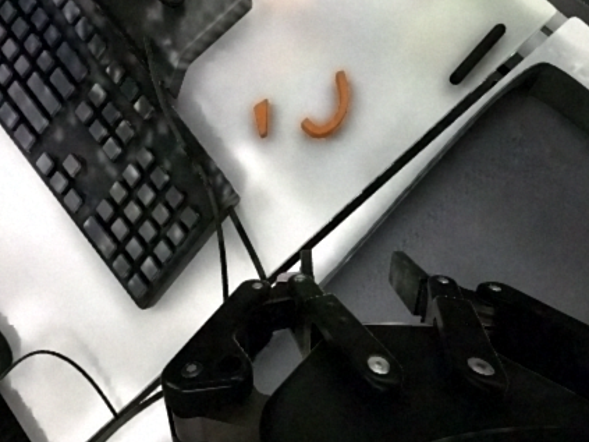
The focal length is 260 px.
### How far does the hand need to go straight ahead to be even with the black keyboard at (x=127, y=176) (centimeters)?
6.8

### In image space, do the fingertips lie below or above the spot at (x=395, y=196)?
below

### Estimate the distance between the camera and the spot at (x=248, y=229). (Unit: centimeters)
24.5

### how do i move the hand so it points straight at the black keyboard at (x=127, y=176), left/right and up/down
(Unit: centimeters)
left by 17.6 / up by 4.7

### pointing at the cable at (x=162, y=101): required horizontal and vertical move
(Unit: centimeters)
left by 14.3 / up by 10.6

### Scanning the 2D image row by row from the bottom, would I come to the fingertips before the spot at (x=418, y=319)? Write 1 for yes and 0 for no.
0

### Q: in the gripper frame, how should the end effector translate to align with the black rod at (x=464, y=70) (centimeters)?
right by 11.8 / up by 13.7

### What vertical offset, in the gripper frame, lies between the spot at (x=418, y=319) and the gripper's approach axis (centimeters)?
down by 7.1

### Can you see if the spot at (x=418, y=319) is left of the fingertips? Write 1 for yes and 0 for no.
0

